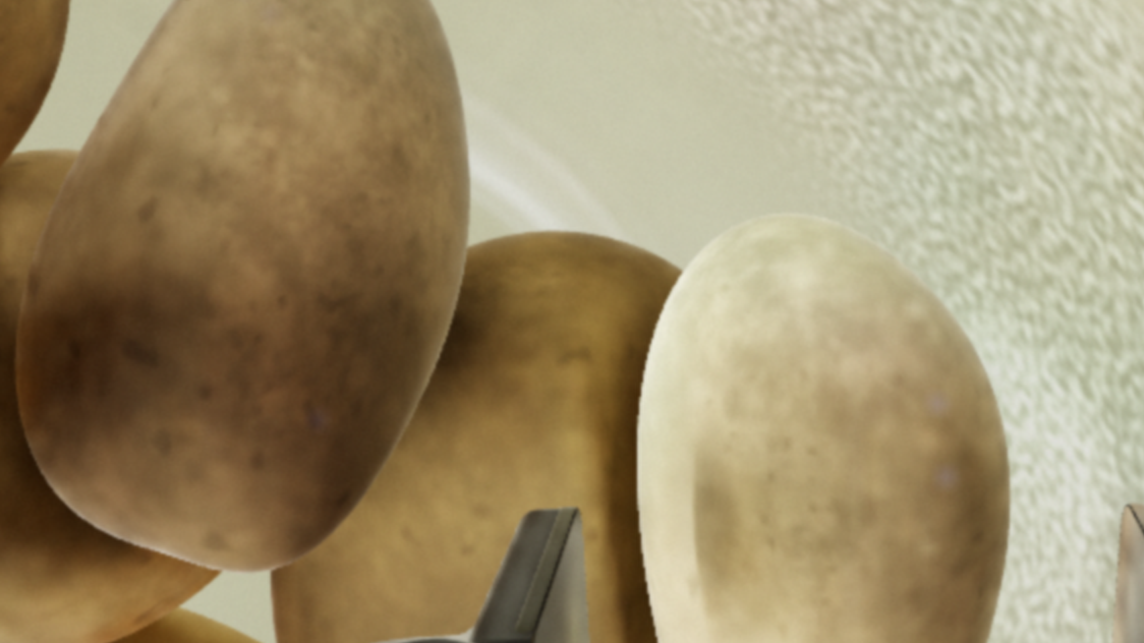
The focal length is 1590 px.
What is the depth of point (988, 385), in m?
0.191
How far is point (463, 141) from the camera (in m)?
0.198
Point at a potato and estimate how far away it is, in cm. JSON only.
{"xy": [756, 513], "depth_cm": 18.2}
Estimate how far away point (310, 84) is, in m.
0.180
